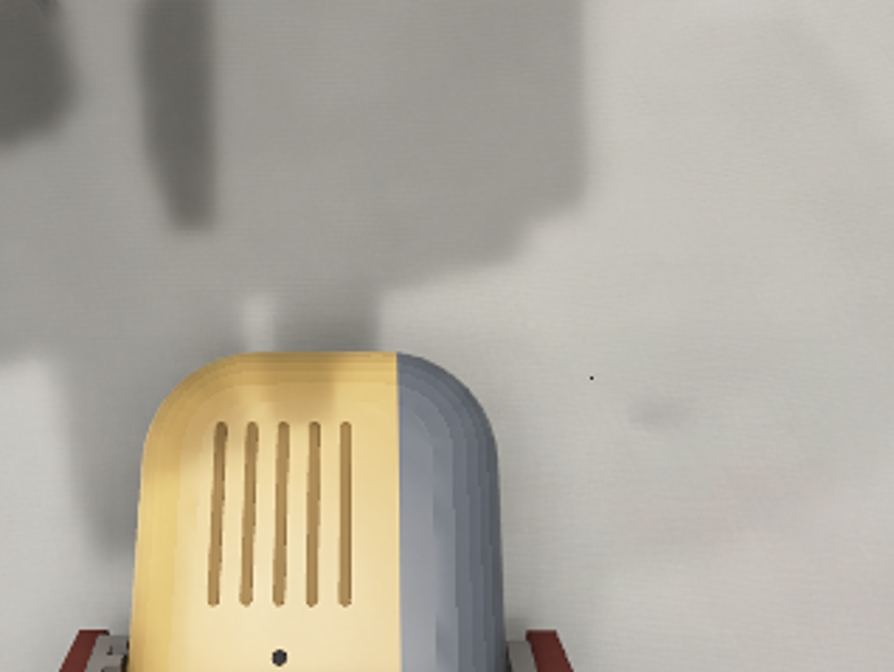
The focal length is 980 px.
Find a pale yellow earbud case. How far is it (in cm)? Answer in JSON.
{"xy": [254, 634], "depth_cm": 11.8}
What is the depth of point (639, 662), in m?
0.15
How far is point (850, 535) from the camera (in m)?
0.15
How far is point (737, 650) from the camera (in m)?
0.15
